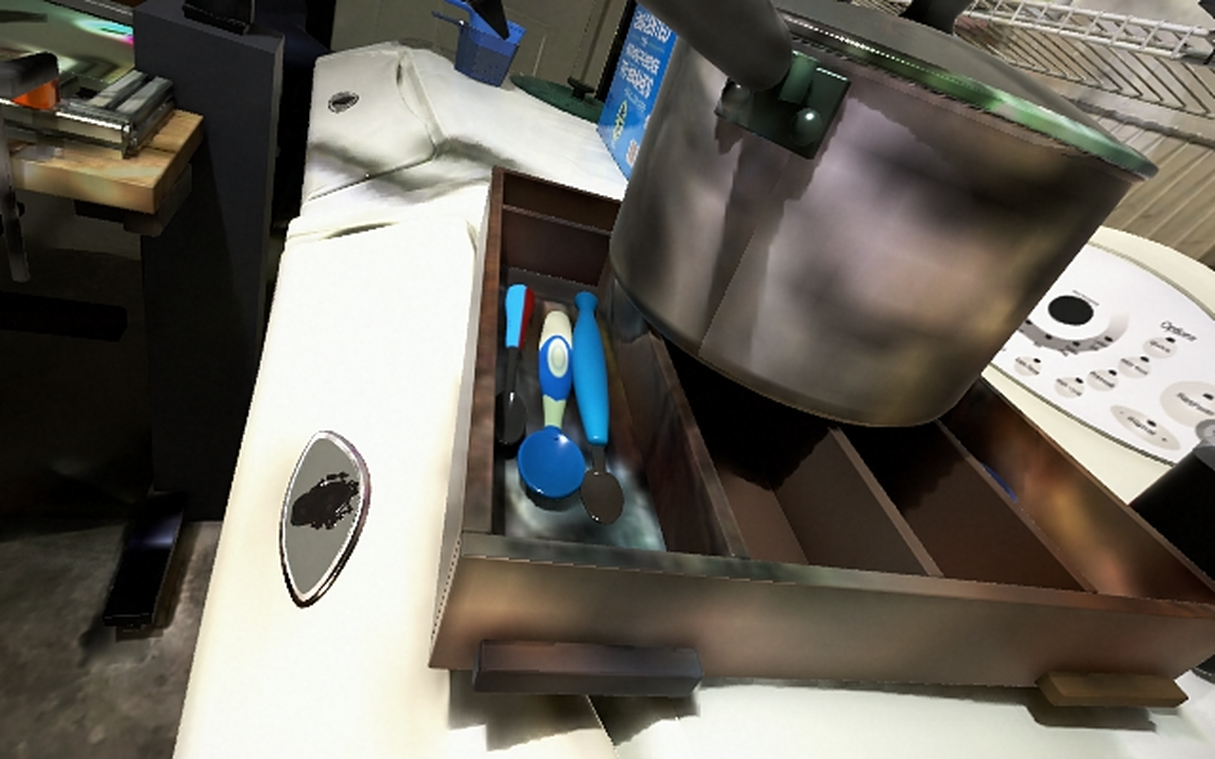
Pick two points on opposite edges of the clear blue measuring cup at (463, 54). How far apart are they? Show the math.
Physical size ≈ 6.6 cm
Opposite edges: (457, 70), (475, 28)
Apparent size = √((475 − 457)² + (70 − 28)²) = 46 px
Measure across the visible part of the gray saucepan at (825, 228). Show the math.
Physical size ≈ 11.0 cm
Opposite edges: (750, 388), (897, 78)
Apparent size = √((897 − 750)² + (388 − 78)²) = 343 px
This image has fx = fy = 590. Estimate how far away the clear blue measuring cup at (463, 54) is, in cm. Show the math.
Depth = focal length × physical size / apparent size = 590 × 6.6 / 46 = 84.7 cm
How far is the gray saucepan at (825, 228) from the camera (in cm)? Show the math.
Depth = focal length × physical size / apparent size = 590 × 11.0 / 343 = 18.9 cm
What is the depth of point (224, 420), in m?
1.005
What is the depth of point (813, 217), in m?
0.193
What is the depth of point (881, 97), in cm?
17.3
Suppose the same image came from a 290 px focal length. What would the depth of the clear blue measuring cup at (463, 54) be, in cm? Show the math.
Depth = focal length × physical size / apparent size = 290 × 6.6 / 46 = 41.6 cm
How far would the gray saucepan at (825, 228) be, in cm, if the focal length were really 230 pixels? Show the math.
Depth = focal length × physical size / apparent size = 230 × 11.0 / 343 = 7.4 cm
